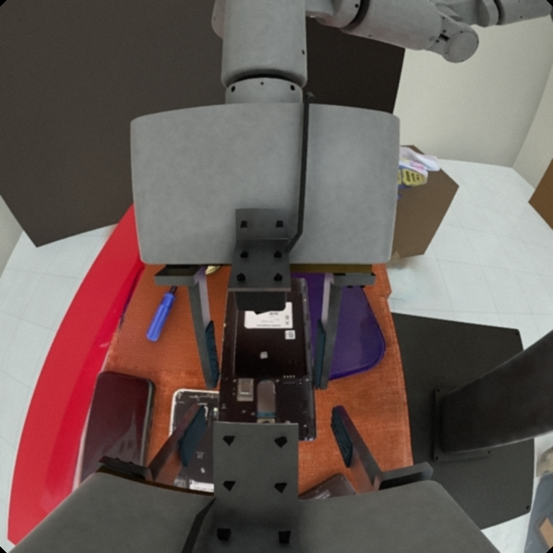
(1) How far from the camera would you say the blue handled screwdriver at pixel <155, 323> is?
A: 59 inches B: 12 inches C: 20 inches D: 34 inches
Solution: B
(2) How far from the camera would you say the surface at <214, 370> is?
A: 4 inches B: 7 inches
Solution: B
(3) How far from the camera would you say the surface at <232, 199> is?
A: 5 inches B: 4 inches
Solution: A
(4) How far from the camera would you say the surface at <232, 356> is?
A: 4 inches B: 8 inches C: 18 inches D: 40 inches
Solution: B
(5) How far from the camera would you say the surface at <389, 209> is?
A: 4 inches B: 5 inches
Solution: B
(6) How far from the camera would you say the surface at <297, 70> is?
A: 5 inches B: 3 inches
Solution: A
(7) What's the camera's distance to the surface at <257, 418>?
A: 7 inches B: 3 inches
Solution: A
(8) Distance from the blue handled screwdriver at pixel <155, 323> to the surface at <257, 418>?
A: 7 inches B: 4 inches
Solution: A
